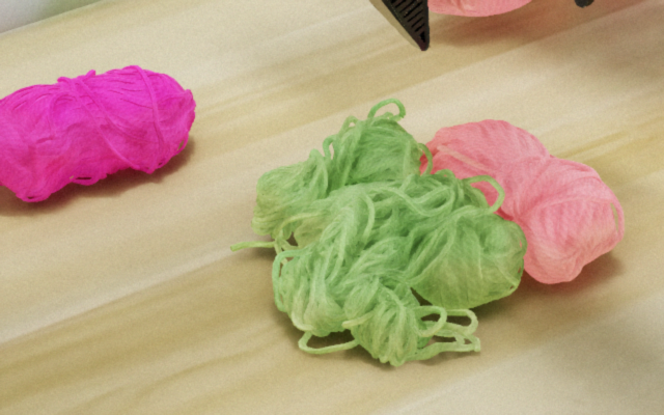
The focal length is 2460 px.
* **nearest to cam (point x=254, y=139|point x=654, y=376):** point x=654, y=376
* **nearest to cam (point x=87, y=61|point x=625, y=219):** point x=625, y=219
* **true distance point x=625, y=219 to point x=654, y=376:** 12 cm
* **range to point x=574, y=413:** 90 cm
